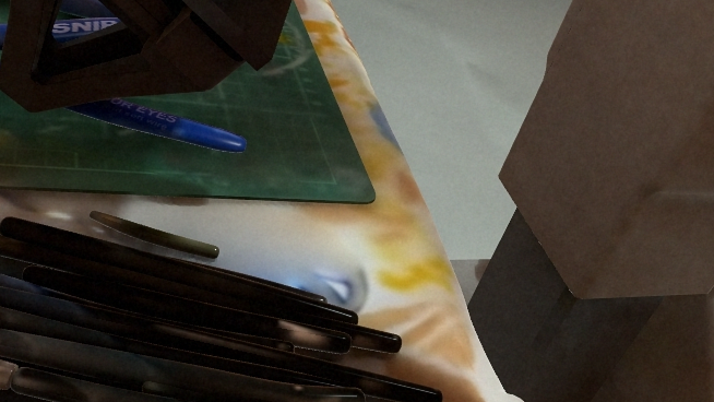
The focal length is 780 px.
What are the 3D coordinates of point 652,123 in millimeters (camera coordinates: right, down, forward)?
(210, -55, 544)

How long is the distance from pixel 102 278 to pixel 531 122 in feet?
1.624

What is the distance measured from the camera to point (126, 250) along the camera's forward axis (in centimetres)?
25.8

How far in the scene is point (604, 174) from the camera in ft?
1.938

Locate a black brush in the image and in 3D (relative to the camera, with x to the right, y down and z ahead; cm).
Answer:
[141,265], at (-6.8, 2.1, 25.7)

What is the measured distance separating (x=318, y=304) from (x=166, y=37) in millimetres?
98

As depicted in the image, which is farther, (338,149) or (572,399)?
(572,399)

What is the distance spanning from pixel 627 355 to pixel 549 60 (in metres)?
0.344

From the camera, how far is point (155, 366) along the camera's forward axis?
22.8 cm

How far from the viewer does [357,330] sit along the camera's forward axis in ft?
0.865

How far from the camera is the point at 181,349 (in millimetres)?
243

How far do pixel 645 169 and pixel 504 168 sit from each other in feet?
0.608

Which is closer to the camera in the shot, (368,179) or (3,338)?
(3,338)

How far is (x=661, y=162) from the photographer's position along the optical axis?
535mm

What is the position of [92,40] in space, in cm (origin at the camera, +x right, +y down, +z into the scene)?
(-9.0, -5.5, 28.0)

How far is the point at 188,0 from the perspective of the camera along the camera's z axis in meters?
0.204

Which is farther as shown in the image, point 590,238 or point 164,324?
point 590,238

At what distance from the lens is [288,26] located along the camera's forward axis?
430 millimetres
